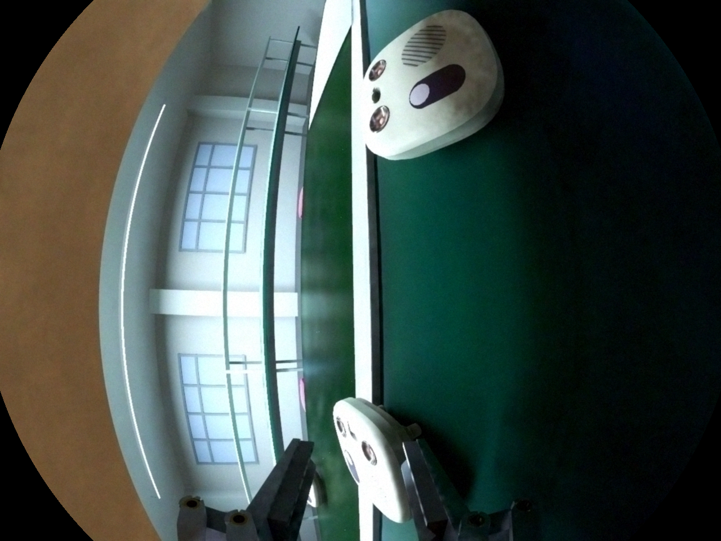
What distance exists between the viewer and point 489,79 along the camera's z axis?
92 mm

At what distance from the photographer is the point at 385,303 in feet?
0.74

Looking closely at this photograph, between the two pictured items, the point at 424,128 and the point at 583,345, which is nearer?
the point at 583,345

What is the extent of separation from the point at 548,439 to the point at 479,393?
0.05 meters

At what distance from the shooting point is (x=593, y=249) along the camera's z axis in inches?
2.86

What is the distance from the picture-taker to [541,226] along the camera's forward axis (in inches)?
3.78

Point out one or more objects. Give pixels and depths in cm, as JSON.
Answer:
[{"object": "white rectangular sheet", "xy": [332, 25], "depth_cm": 46.2}]

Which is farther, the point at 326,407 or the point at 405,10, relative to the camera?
the point at 326,407

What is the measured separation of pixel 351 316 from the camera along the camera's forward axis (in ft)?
0.91

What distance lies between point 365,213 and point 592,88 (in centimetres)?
21.2

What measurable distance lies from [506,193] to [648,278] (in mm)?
80

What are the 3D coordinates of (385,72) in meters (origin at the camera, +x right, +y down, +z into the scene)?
(0.017, -0.137, 0.145)

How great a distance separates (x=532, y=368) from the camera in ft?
0.31

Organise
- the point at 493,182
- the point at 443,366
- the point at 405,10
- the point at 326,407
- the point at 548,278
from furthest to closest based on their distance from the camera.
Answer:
the point at 326,407
the point at 405,10
the point at 443,366
the point at 493,182
the point at 548,278

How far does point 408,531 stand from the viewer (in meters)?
0.16

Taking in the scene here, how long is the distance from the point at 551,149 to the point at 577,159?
0.048 ft

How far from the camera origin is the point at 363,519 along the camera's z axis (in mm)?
224

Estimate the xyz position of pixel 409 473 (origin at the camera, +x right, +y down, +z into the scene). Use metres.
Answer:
(0.025, 0.103, 0.104)
